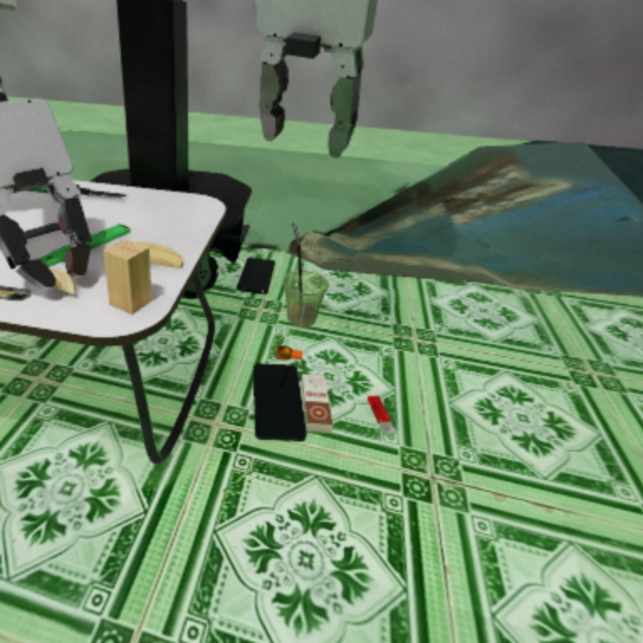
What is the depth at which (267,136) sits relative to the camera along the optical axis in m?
0.70

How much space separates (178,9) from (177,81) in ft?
0.55

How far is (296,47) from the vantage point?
0.55m

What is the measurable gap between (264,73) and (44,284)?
45.5cm

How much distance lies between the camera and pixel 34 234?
78.0 centimetres

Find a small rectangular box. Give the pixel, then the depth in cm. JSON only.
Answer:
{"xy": [313, 395], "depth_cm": 105.9}

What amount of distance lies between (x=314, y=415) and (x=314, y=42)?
2.376 feet

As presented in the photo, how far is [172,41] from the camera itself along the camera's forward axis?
96.1 centimetres

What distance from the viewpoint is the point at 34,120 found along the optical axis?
0.59m

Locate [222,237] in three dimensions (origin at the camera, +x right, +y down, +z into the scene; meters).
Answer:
(-0.302, -0.255, 1.338)

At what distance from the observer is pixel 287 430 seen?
0.98 metres

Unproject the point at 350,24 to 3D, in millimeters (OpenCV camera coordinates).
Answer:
(39, -372, 534)

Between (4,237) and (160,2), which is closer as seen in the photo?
(4,237)

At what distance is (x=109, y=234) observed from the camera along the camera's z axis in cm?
80.7

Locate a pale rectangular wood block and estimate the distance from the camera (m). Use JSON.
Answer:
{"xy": [125, 287], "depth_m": 0.617}

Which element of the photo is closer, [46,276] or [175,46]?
[46,276]

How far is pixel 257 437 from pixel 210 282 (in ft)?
1.68

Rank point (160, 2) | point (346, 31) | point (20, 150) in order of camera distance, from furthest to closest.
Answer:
point (160, 2), point (20, 150), point (346, 31)

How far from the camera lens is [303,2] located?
20.89 inches
